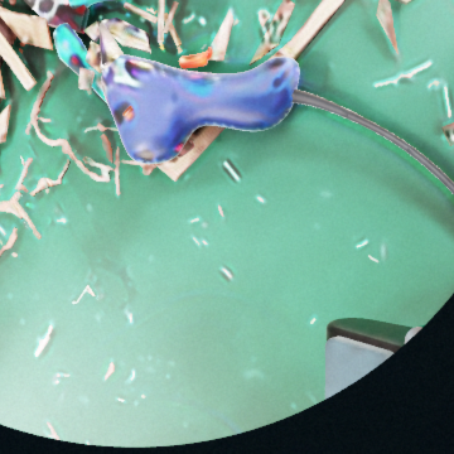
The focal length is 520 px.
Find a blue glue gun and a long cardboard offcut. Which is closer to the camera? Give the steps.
Blue glue gun: at (139, 105), depth: about 30.5 cm
Long cardboard offcut: at (20, 72), depth: about 36.6 cm
Comparison: 30.5 < 36.6
Closer: blue glue gun
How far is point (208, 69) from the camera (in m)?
0.332
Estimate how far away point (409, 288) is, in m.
0.281
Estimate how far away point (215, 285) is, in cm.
31.4
